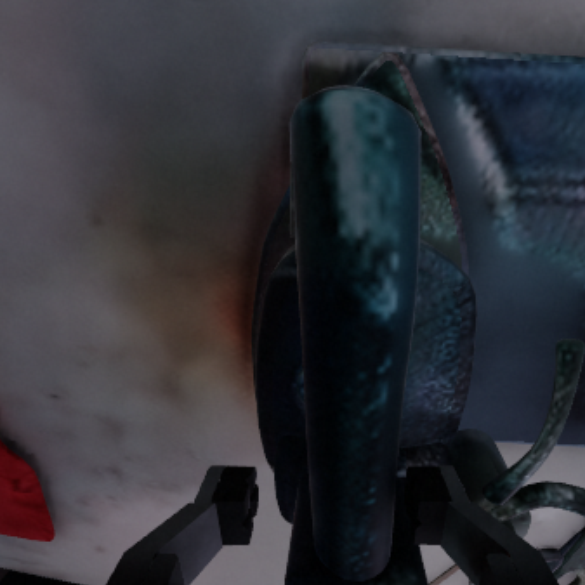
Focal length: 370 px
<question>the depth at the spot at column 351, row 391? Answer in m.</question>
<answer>0.088 meters</answer>
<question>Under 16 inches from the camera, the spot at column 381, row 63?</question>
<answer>yes</answer>
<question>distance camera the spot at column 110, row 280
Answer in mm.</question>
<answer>231 millimeters</answer>
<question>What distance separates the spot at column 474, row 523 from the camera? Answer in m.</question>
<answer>0.084 meters</answer>
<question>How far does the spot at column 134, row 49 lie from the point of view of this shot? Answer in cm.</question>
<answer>19.8 centimeters</answer>
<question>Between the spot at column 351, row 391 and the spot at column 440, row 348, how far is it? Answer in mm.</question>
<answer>78 millimeters</answer>
